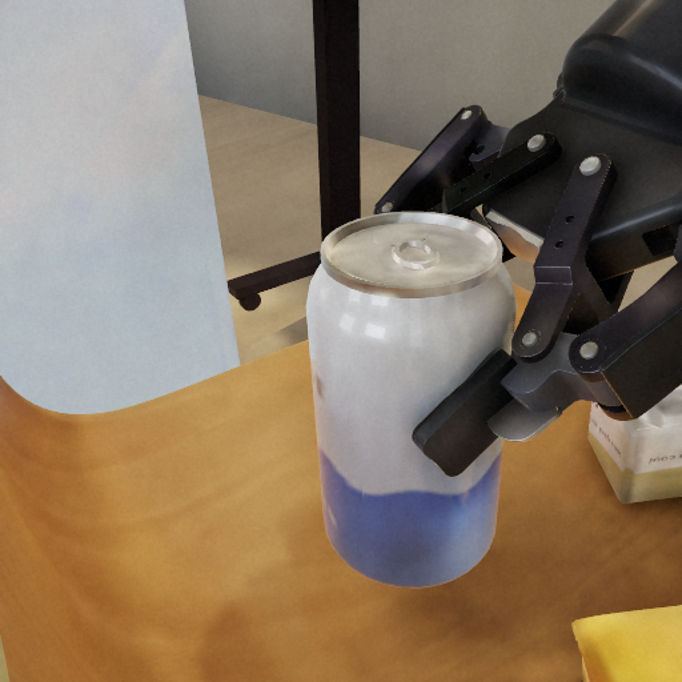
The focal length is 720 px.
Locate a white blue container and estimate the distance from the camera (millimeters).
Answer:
(402, 357), 199 millimeters

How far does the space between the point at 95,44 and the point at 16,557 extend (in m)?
0.571

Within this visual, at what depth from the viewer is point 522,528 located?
1.062 feet

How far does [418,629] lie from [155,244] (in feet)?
1.857

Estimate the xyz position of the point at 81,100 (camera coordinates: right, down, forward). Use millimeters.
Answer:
(-235, -218, 651)

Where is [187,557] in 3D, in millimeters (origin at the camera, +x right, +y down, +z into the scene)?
(-67, 94, 313)

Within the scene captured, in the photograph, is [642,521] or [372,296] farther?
[642,521]

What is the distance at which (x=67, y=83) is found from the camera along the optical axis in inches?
25.08

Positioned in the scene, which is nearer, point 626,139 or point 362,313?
point 362,313

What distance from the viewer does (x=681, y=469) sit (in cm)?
31.1

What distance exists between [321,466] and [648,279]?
5.493ft

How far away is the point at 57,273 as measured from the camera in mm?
692

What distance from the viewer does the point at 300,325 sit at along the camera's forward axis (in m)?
1.631

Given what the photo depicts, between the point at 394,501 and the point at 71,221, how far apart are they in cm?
55.5

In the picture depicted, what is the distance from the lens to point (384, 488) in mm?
227

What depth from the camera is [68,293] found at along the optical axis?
0.706 metres

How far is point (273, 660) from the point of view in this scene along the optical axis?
0.890 ft

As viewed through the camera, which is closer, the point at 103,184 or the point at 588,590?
the point at 588,590
